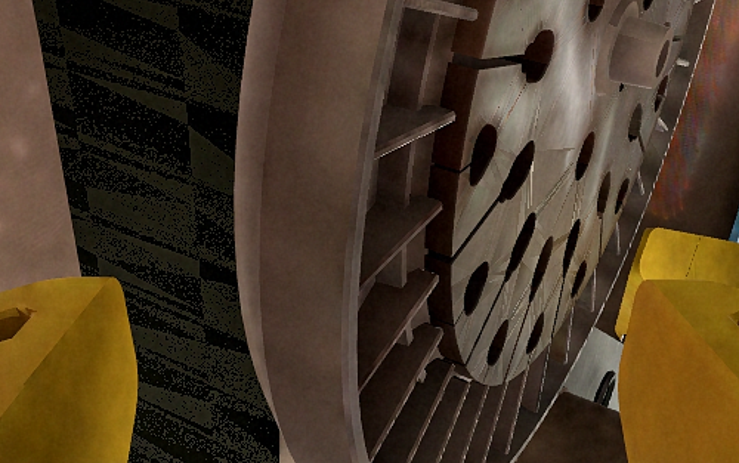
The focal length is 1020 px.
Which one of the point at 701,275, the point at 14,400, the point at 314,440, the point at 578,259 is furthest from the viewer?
the point at 701,275

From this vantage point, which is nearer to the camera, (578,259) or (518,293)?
(518,293)

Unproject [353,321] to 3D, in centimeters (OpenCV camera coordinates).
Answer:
(-0.2, 1.0, 11.8)

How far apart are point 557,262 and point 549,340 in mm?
23

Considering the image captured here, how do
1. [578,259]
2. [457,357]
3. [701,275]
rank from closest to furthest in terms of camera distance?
[457,357], [578,259], [701,275]

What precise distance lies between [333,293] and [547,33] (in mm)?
60

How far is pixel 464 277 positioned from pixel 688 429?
0.257 feet

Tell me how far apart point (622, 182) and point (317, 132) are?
0.145 m

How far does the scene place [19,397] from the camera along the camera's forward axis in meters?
0.061

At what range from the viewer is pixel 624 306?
30.9cm

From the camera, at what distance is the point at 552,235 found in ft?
0.618

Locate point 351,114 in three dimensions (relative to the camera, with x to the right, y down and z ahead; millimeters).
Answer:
(-2, -12, 106)

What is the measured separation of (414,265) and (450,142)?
0.020 meters

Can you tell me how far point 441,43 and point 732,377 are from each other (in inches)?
2.89

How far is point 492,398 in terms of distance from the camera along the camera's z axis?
0.201m

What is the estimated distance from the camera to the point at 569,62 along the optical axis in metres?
0.163

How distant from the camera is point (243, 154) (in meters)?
0.119

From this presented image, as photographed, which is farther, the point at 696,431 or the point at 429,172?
the point at 429,172

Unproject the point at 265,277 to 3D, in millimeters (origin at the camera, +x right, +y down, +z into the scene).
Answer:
(-12, 5, 119)

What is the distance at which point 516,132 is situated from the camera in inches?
5.89

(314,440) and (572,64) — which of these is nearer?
(314,440)

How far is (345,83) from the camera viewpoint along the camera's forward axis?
0.345 ft

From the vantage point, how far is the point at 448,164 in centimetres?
13.4
